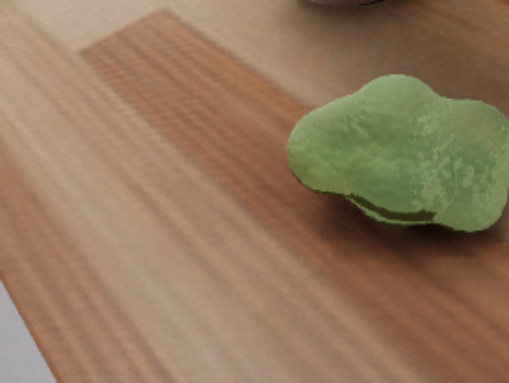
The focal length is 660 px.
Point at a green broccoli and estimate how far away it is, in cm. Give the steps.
Pixel: (413, 181)
Edge pixels: (301, 117), (507, 189)
Apparent span = √((507 - 301)² + (189 - 117)²) = 218 px
Actual span ≈ 3.8 cm
Depth = focal length · actual span / apparent span = 660 · 3.8 / 218 = 11.5 cm
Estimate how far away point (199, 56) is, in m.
0.179
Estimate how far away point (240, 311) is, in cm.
11.7
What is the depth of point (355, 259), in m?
0.121
